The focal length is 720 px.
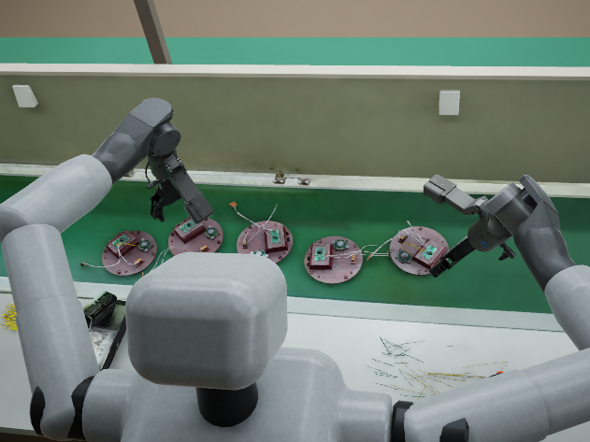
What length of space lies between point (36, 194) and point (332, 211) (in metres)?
0.742

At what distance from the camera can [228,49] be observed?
81.17 inches

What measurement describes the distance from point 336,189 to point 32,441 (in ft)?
4.075

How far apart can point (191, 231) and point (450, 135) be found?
2.000ft

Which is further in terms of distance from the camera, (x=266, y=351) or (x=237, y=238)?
(x=237, y=238)

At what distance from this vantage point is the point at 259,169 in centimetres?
173.1

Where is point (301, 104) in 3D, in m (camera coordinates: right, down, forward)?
(0.014, -0.252, 1.547)

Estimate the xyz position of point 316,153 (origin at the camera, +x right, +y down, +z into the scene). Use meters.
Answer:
(0.050, -0.155, 1.660)

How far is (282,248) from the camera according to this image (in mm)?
1567

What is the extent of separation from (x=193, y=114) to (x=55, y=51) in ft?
2.515

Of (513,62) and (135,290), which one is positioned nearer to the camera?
(135,290)

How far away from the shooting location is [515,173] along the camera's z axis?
161.6 cm

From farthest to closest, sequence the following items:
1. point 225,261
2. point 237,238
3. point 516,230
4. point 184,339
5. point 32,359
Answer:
point 237,238 > point 516,230 > point 32,359 > point 225,261 > point 184,339

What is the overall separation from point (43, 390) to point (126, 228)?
787 mm

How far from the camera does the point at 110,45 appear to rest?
2139 mm

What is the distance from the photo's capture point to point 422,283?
1.490 metres

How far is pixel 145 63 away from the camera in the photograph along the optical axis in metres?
2.066

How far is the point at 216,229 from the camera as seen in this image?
162.7 cm

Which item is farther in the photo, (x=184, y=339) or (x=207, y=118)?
(x=207, y=118)

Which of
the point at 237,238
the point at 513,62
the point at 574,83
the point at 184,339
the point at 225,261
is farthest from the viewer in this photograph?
the point at 513,62

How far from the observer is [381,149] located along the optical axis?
1620mm

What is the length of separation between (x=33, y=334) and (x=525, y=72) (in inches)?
40.08

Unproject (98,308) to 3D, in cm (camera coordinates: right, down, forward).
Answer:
(-38.6, 17.3, 141.4)
